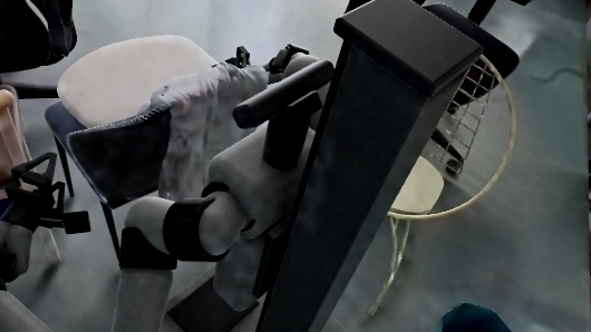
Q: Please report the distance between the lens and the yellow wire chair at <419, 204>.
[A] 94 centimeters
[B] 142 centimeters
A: B
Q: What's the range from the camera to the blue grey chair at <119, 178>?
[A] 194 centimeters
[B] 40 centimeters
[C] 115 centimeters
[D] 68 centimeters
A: C
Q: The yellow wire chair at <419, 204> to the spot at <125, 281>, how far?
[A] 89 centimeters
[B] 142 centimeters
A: A
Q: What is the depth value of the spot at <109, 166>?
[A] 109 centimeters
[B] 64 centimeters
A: A
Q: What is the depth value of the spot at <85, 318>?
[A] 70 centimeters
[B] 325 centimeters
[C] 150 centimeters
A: C
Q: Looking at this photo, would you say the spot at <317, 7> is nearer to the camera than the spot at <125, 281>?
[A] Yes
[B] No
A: B
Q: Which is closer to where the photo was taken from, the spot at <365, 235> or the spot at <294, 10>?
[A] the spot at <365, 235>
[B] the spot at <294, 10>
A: A
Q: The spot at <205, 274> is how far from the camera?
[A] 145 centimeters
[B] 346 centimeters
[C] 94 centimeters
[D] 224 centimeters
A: A
